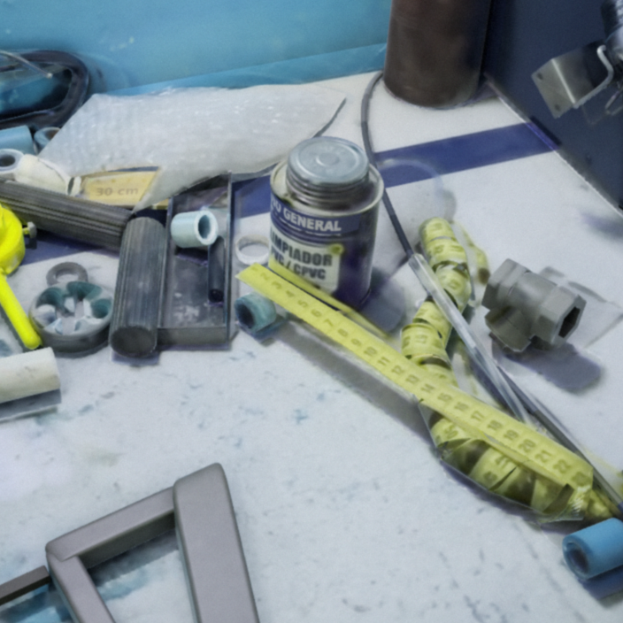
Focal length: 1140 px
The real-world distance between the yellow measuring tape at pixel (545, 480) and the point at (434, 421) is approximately 6 centimetres.
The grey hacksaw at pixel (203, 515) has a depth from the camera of 54 centimetres.
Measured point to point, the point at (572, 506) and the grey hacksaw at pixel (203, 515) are 18 centimetres apart.
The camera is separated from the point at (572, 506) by 56 centimetres.
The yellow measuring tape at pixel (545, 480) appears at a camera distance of 57 centimetres.
